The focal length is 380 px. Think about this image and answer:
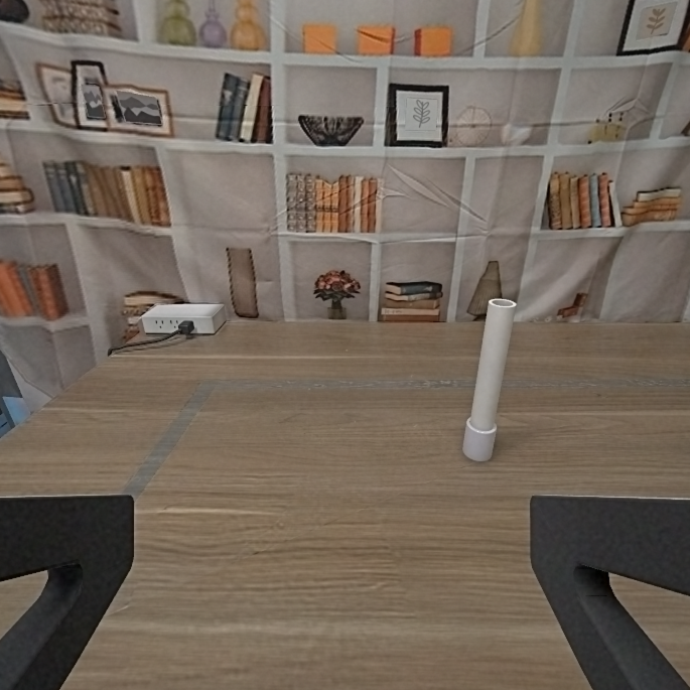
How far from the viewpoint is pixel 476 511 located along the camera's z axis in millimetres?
379

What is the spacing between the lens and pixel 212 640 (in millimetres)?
281

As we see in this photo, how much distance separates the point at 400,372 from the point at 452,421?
0.15m

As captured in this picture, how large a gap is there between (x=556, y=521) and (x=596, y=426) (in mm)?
531

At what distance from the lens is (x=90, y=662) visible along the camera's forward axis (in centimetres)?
27.0

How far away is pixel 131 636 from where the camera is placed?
0.28m

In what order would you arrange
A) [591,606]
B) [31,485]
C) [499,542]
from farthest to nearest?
[31,485], [499,542], [591,606]

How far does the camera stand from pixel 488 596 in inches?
11.99

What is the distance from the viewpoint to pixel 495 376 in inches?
15.59

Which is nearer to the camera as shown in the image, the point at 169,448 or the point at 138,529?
the point at 138,529

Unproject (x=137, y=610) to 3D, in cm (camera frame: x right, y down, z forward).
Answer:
(-16.1, 20.9, 30.0)

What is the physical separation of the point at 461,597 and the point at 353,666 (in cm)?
9.9

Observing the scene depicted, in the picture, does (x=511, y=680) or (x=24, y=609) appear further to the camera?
(x=24, y=609)

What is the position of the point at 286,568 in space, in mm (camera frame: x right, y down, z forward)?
(-49, 195, 329)

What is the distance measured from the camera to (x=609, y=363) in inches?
25.82

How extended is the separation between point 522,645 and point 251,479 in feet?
0.93

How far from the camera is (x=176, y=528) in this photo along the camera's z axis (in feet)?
1.20
